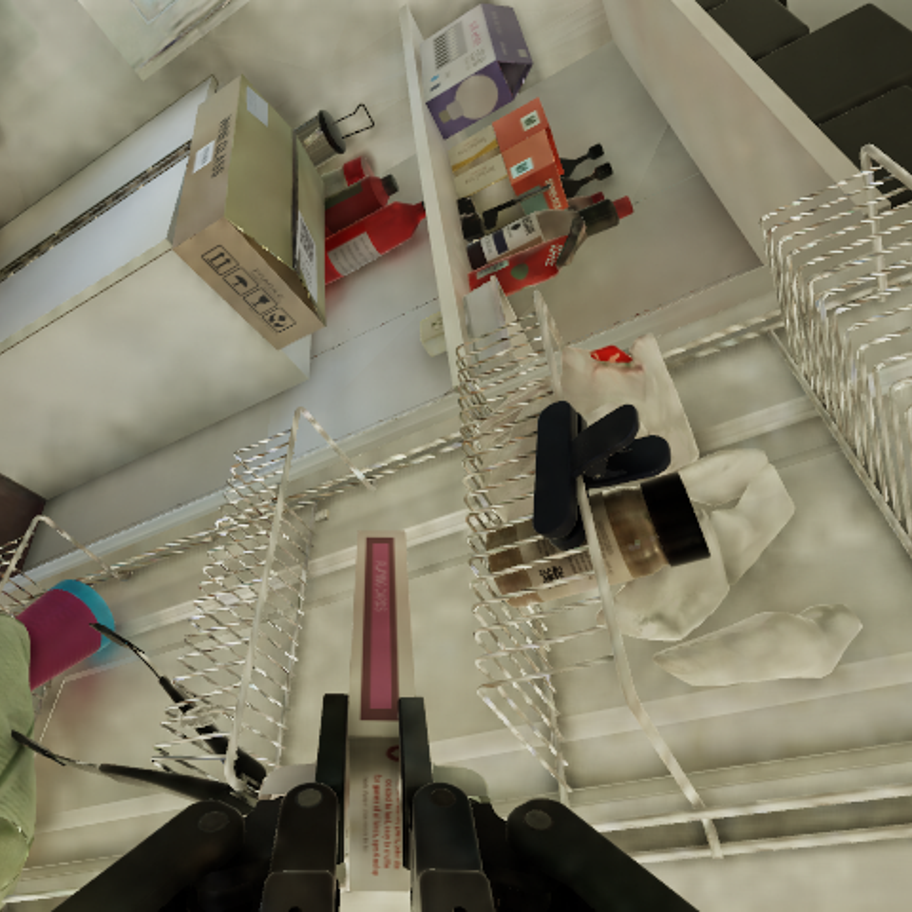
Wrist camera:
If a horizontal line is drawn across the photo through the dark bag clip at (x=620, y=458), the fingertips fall below it.
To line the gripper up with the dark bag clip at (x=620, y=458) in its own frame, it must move 1.6 inches up.
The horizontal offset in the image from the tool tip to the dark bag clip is 4.6 inches to the right.
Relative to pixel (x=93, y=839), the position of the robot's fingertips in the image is higher.
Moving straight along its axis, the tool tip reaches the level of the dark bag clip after 6.0 inches.
